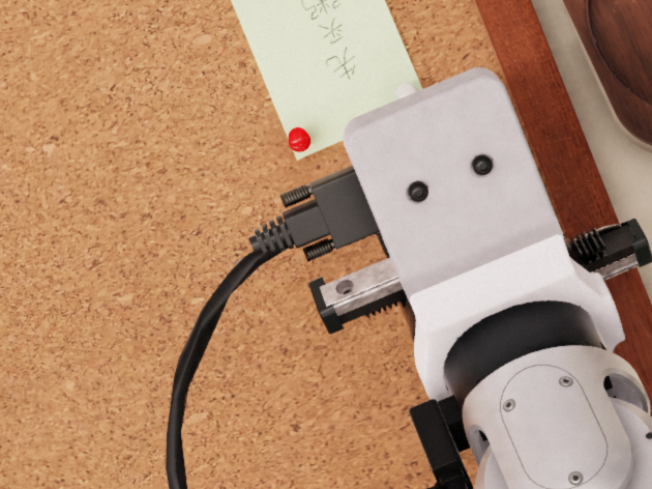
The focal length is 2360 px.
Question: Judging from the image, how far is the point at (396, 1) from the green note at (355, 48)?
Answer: 23 mm.

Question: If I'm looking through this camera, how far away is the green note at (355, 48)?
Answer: 845 mm.

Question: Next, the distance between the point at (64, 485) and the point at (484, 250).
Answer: 216 mm.

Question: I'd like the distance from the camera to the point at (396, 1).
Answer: 847 mm.

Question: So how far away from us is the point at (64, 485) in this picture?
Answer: 834 mm.

